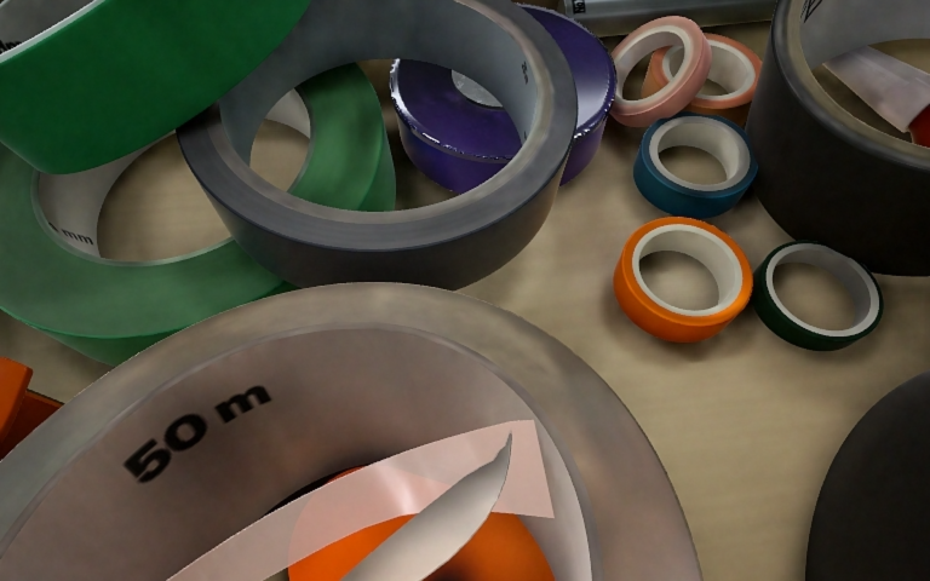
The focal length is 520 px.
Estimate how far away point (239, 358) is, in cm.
9.3
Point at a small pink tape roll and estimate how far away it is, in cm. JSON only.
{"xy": [632, 52], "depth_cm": 17.9}
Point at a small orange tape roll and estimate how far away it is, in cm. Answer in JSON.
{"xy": [641, 301], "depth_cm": 13.5}
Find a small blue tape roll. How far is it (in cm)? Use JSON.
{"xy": [732, 151], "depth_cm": 16.3}
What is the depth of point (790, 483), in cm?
12.4
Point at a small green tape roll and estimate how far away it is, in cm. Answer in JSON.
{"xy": [828, 262], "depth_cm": 14.7}
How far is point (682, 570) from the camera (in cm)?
5.9
